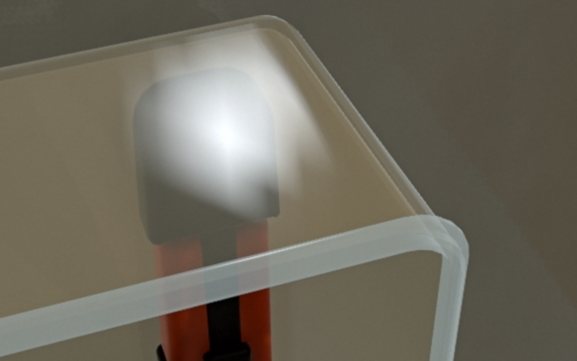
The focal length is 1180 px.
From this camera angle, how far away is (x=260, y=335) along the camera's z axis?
0.215 meters

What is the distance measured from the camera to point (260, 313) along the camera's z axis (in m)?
0.211

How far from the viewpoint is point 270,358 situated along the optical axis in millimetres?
222

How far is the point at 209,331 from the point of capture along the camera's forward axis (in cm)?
20.9

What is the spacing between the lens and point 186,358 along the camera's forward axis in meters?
0.212

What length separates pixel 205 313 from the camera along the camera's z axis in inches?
8.10

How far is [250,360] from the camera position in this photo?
0.215 meters

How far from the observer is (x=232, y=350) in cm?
21.3

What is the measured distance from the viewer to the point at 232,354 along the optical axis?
21.2cm
